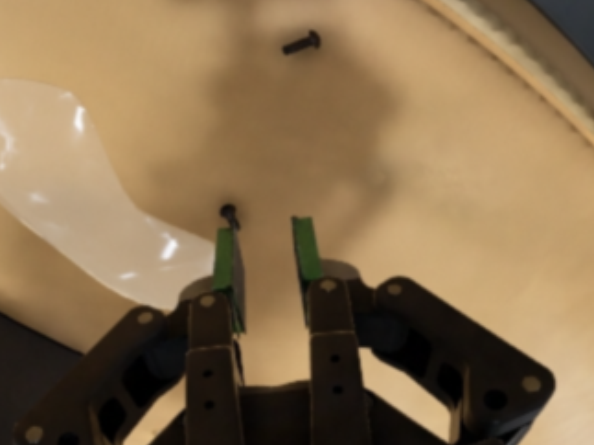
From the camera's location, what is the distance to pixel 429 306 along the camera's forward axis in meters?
0.11

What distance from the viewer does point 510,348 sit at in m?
0.09

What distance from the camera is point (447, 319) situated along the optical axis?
104 millimetres

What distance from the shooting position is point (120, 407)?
0.10m

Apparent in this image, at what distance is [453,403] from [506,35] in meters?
0.15

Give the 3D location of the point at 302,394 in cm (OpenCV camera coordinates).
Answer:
(0.2, 4.1, 9.4)

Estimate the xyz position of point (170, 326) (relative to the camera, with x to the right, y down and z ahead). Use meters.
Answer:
(-0.038, 0.032, 0.118)

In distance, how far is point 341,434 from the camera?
7.7 cm

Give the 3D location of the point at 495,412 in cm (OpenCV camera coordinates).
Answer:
(4.4, 4.4, 7.8)

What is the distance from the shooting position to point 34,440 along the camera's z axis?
7.6cm

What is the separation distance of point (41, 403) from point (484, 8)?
8.49 inches

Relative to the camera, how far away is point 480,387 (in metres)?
0.09

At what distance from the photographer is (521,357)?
0.293 feet

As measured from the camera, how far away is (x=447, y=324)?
0.337 ft
